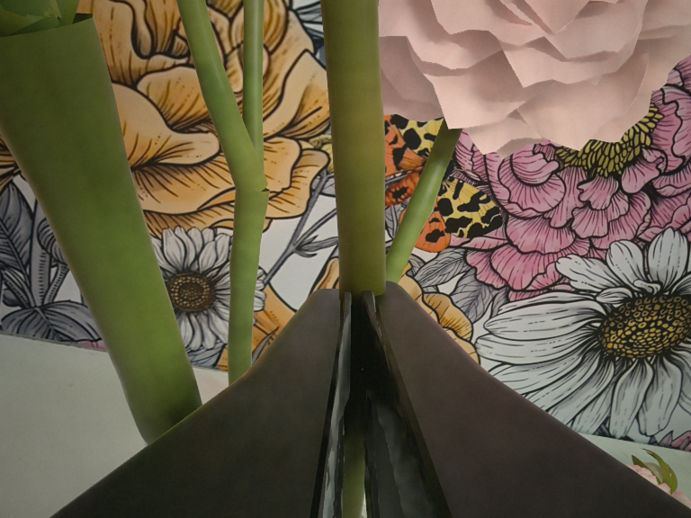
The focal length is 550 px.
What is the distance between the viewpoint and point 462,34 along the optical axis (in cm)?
9.5

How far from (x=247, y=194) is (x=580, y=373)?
1.840ft

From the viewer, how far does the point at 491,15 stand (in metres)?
0.091

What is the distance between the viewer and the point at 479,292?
20.34 inches

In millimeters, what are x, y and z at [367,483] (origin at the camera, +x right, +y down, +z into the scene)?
(3, 28, 68)

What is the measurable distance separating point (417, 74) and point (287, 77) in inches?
12.82

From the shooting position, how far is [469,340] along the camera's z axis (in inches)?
21.22

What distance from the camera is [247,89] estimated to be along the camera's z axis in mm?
98

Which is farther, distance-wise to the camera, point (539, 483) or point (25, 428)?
point (25, 428)

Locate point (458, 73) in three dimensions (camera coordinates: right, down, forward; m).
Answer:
(0.020, -0.033, 0.098)

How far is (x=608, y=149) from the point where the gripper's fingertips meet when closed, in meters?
0.464

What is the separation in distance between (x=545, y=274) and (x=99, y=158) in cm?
51.9

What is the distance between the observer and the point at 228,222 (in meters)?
0.454

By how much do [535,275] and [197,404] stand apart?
49.6 centimetres

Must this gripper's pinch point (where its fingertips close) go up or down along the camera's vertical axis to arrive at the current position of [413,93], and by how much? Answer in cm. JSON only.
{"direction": "up", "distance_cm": 4.2}

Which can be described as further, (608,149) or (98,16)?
(608,149)

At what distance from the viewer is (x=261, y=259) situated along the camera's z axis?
0.473 m

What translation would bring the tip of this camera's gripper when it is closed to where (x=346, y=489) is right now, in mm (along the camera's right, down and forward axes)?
(-1, 25, 2)

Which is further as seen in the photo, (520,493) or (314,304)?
(314,304)

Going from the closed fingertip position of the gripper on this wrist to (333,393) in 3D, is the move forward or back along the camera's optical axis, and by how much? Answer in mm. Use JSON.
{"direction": "back", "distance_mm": 37}

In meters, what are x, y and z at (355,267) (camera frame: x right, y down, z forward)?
(0.001, 0.001, 0.065)

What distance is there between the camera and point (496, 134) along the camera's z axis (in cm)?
10.5

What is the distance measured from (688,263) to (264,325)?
0.411 metres

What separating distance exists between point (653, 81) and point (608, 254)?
454 millimetres

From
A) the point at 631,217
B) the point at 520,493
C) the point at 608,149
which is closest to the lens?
the point at 520,493

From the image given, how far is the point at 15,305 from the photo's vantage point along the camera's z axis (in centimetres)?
45.7

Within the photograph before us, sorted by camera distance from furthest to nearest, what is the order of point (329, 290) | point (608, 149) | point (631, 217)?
point (631, 217), point (608, 149), point (329, 290)
